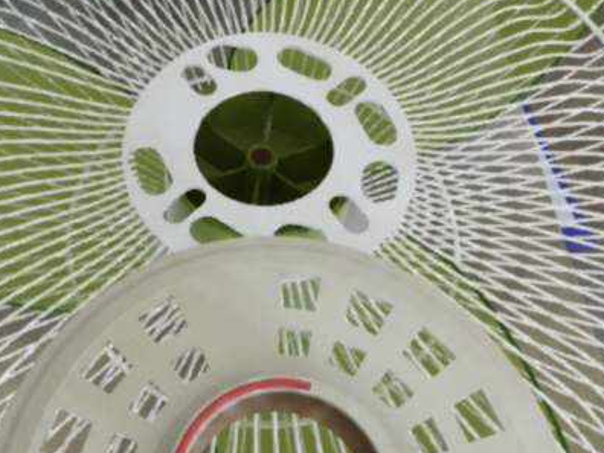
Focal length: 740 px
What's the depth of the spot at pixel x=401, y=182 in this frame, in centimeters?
23.8 centimeters, roughly.
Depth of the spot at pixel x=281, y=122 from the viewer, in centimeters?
About 28.6 centimeters from the camera.
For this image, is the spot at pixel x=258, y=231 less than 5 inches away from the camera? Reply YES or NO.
NO
